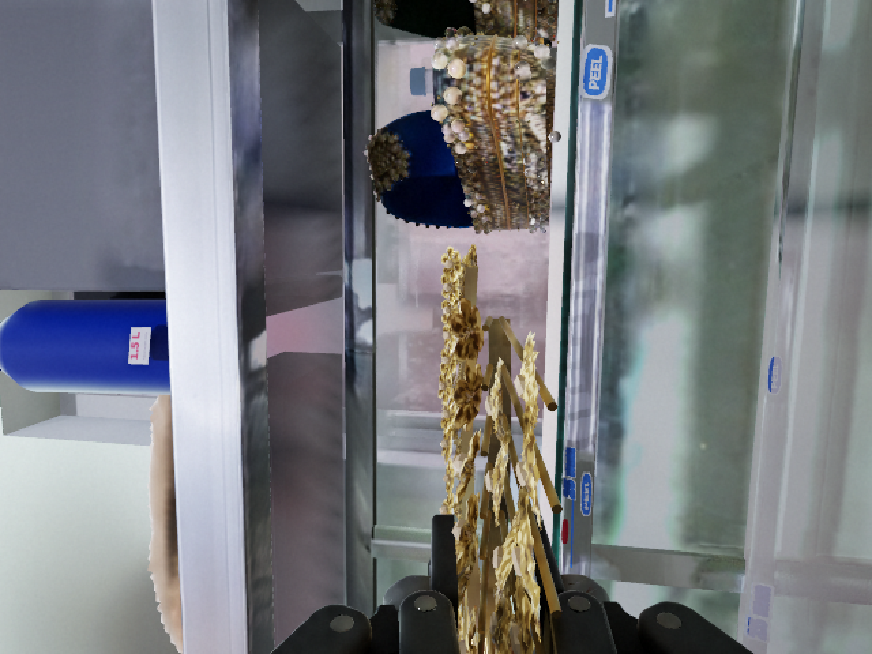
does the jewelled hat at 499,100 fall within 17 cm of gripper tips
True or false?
False.
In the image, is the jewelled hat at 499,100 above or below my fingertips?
Above.
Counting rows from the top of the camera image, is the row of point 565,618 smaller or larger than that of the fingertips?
Larger.
